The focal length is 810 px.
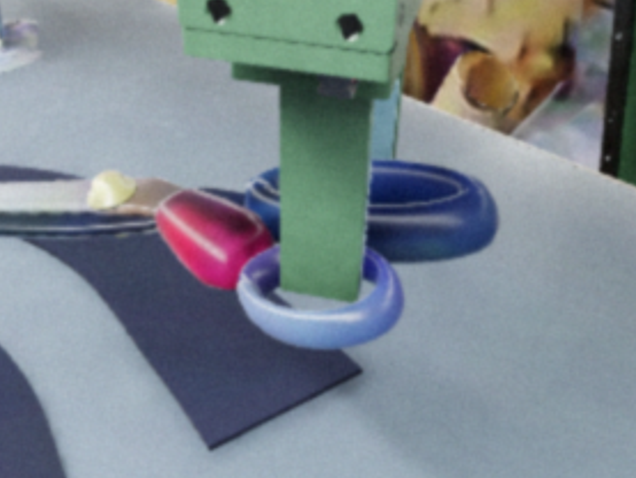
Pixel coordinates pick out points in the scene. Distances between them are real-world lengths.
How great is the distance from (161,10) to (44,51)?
0.476 feet

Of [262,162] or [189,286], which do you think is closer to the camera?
[189,286]

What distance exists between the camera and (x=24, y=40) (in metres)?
0.845

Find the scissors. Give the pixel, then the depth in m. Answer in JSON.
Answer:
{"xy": [239, 228], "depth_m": 0.259}

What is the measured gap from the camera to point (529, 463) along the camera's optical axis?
332 millimetres

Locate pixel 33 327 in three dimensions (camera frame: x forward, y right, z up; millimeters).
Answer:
(445, -155, -48)

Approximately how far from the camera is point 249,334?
1.359 feet

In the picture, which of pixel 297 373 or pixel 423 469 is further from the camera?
pixel 297 373

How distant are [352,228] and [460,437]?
0.157 metres

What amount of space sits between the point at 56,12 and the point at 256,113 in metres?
0.419

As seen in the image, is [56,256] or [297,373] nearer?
[297,373]

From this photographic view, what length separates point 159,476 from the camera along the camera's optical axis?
0.348 meters

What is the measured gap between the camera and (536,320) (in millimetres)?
404

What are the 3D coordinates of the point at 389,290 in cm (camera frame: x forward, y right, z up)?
(22.9, 2.0, -1.5)

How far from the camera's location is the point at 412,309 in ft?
1.385

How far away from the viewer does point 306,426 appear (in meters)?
0.362

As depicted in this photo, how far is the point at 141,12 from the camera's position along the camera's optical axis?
0.906m

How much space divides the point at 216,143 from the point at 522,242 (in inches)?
10.04
